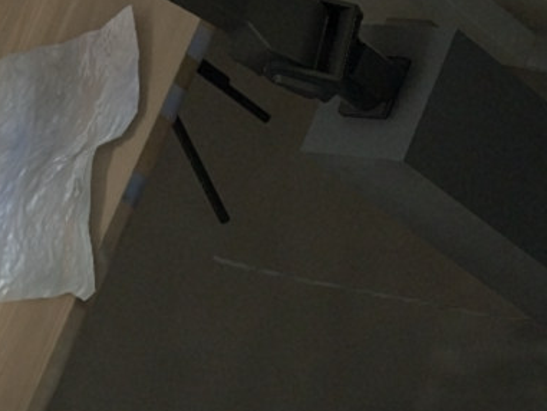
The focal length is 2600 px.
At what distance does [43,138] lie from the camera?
2.765 metres

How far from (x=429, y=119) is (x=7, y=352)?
534 millimetres

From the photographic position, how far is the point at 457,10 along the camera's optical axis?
350.6 cm

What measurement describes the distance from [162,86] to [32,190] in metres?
0.179

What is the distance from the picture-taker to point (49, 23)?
9.484 ft

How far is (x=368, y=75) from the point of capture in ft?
7.957

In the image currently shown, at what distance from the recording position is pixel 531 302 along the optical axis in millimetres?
2700

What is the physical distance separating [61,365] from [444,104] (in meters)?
0.493

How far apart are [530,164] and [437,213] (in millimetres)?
102

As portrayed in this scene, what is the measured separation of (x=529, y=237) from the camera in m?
2.538

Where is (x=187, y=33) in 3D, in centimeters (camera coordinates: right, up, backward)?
(-9.0, 17.9, -271.5)

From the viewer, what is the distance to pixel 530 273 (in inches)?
102.36

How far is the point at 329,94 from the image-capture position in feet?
7.917

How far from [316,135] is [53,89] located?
1.301 feet

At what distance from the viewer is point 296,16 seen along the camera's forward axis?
2.400m

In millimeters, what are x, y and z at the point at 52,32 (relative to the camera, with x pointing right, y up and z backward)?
(-245, 192, -2879)

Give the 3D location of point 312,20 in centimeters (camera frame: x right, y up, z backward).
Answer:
(3.6, 17.1, -240.7)
